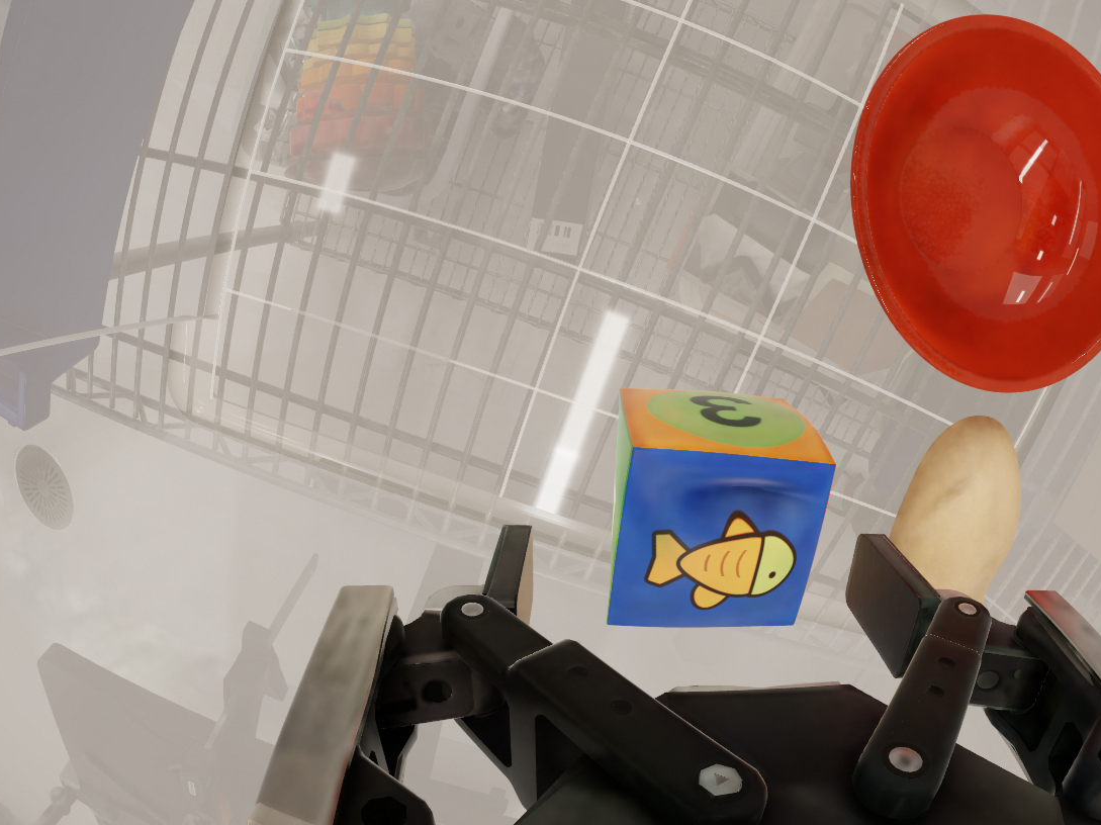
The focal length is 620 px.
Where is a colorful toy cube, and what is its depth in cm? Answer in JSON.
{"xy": [751, 476], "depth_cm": 21.4}
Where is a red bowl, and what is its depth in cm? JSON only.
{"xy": [1041, 163], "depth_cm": 22.1}
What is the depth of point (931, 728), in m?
0.076
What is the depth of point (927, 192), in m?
0.236
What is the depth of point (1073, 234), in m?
0.227
